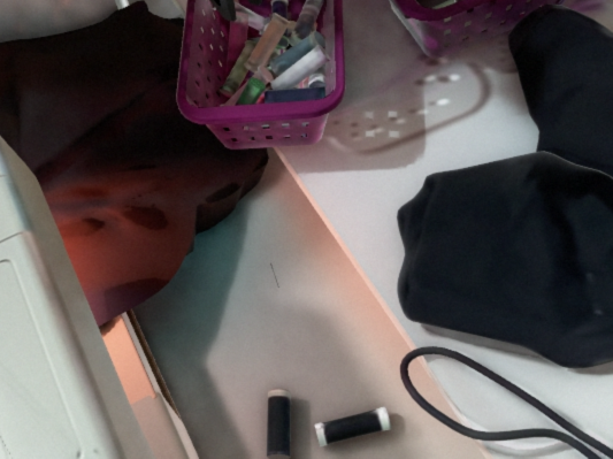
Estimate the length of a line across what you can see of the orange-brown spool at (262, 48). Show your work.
Actual span ~ 5.4 cm
Edges: (249, 70), (283, 17)
Span in the image = sqrt((283 - 249)**2 + (70 - 17)**2) = 63 px
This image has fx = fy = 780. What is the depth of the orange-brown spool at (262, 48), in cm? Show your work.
Depth = focal length * actual span / span in the image = 780 * 5.4 / 63 = 66.9 cm
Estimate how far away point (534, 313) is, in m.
0.532
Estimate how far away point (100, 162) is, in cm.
68.1
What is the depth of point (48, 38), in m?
0.792
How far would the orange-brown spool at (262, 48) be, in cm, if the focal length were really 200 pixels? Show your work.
Depth = focal length * actual span / span in the image = 200 * 5.4 / 63 = 17.1 cm
